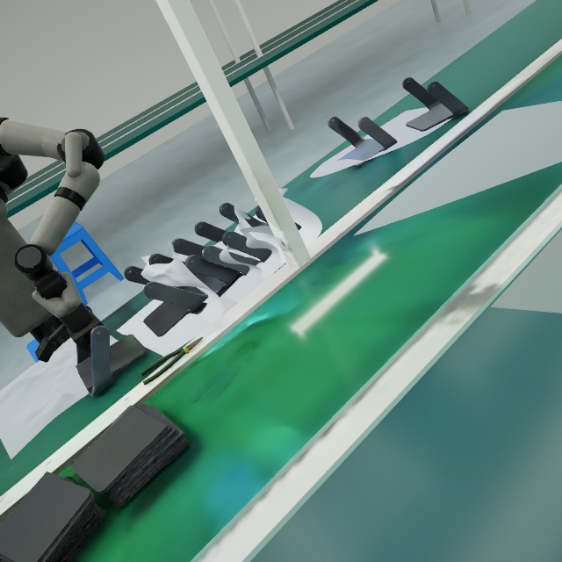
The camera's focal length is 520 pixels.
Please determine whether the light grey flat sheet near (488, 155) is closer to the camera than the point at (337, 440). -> Nope
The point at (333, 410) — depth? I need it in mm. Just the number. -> 799
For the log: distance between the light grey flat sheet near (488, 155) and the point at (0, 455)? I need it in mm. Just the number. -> 1267
